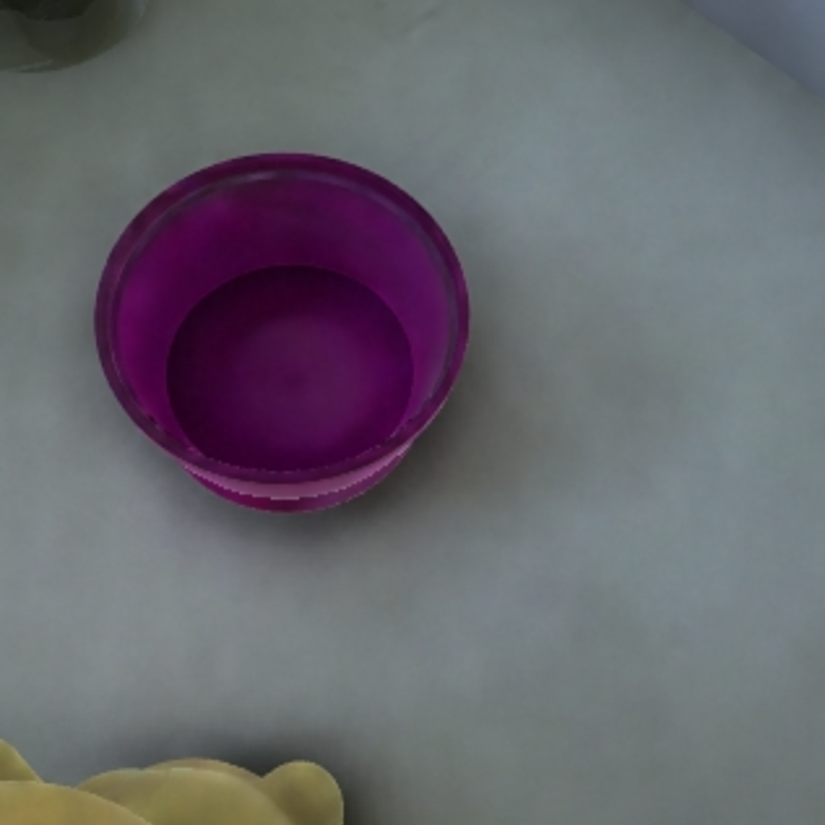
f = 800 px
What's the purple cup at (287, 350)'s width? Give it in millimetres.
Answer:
~59 mm
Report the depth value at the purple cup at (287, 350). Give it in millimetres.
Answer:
~158 mm
